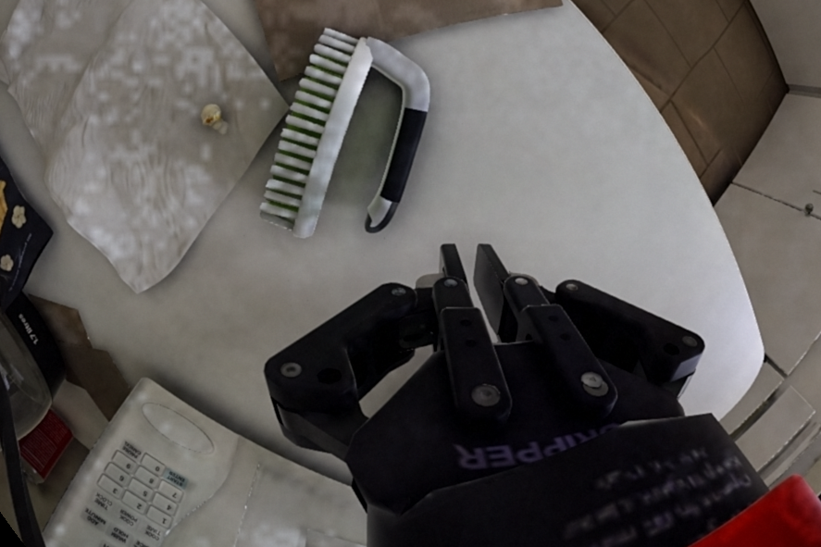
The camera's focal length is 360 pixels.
<question>Do you know how far the fingertips are from the black popcorn bag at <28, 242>?
A. 0.59 meters
B. 0.36 meters
C. 0.98 meters</question>
<answer>B</answer>
<question>how much left or right till im lined up with the white towel at <86, 75>
A. 0.25 meters to the left
B. 0.25 meters to the right</question>
<answer>A</answer>
<question>Tell me the end-effector-frame translation to the spot at <252, 45>.
A. 0.11 meters to the right, 0.11 meters down, 0.04 meters forward
B. 0.11 meters to the right, 0.11 meters up, 0.04 meters forward
C. 0.11 meters to the left, 0.11 meters up, 0.04 meters forward
D. 0.11 meters to the left, 0.11 meters down, 0.04 meters forward</question>
<answer>C</answer>
<question>Does the TCP fall short of the white towel at <86, 75> after 0.09 meters along its heading?
A. No
B. Yes</question>
<answer>A</answer>
<question>For alignment with the spot at <36, 312>, is a rightward move of the end effector required?
A. Yes
B. No</question>
<answer>B</answer>
